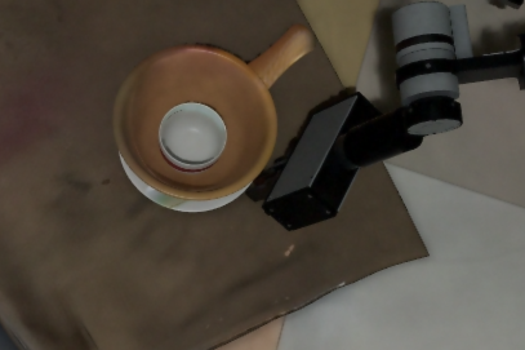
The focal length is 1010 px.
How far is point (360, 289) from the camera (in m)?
1.205
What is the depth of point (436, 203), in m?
1.245
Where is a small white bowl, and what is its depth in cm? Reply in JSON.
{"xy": [196, 142], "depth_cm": 119.4}
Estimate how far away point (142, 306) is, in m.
1.156
